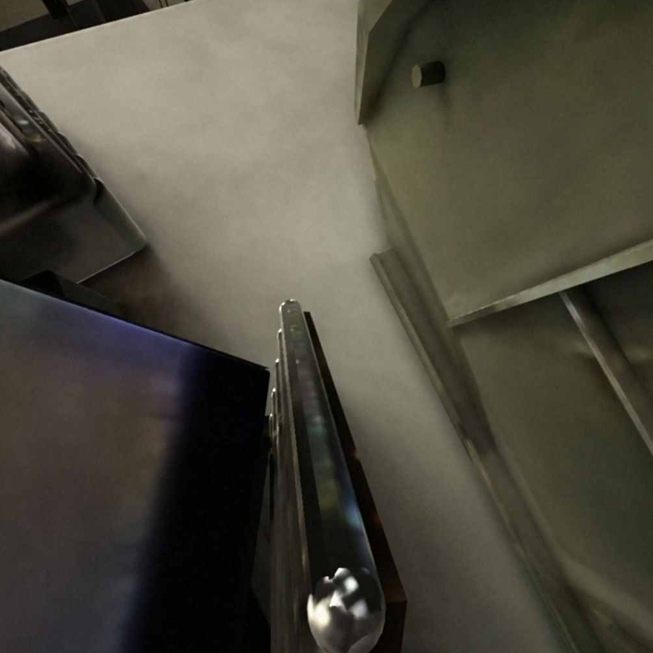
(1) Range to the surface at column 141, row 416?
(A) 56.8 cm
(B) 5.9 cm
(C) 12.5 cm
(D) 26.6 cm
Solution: (B)
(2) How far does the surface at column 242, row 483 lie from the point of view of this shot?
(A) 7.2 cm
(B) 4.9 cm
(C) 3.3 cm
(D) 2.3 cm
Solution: (A)
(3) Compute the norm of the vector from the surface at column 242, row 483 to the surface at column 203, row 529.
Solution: 1.0 cm.
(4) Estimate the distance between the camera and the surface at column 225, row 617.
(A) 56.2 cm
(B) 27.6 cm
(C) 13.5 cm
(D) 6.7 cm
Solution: (D)
